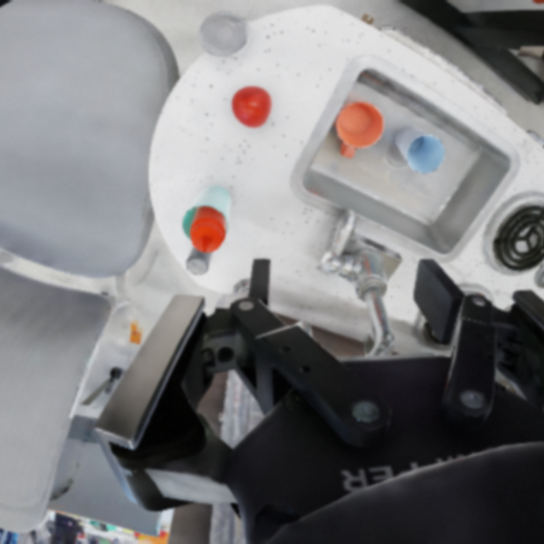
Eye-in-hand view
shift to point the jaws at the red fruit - left 5.6cm / up 7.2cm
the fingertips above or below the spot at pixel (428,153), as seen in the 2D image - below
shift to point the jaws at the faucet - right 6.6cm / down 13.6cm
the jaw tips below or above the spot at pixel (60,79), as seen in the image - below
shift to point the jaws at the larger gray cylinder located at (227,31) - left 7.2cm / up 13.5cm
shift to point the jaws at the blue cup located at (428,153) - right 15.9cm / up 1.3cm
